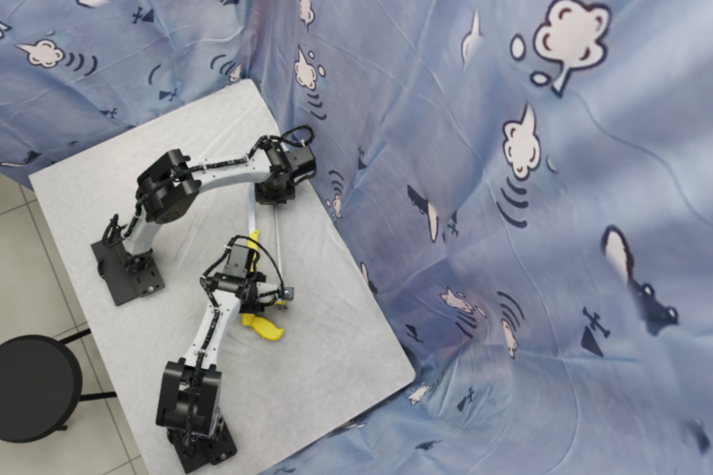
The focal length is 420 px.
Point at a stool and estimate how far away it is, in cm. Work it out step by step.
Position in the image: (17, 397)
Endpoints: (18, 336), (56, 430)
Apparent size = √((56 - 18)² + (430 - 336)²) = 101 px
True size ≈ 32.1 cm
Distance = focal length · true size / apparent size = 420 · 32.1 / 101 = 133.5 cm
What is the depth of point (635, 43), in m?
0.31
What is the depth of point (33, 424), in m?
1.30
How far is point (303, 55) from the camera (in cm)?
87.2
